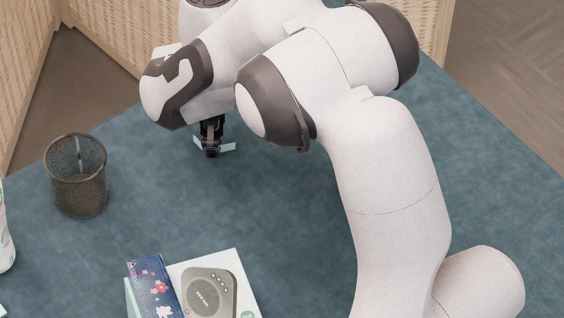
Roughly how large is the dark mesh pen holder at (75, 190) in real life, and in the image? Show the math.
Physical size ~ 12.9 cm
Edges: (73, 133), (78, 219)
Size in the image = sqrt((78 - 73)**2 + (219 - 133)**2) = 86 px
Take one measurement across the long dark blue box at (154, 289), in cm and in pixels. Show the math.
Physical size ~ 5.6 cm
Edges: (134, 296), (172, 283)
Size in the image = sqrt((172 - 134)**2 + (296 - 283)**2) = 40 px
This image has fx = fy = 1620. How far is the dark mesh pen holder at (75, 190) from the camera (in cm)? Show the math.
Depth = focal length * physical size / size in the image = 1620 * 12.9 / 86 = 243.0 cm
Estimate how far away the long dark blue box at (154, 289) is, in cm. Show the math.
Depth = focal length * physical size / size in the image = 1620 * 5.6 / 40 = 226.8 cm
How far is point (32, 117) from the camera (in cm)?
346.6
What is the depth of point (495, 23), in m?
3.657
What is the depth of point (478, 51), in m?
3.604
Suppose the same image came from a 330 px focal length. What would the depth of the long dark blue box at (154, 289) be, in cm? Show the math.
Depth = focal length * physical size / size in the image = 330 * 5.6 / 40 = 46.2 cm
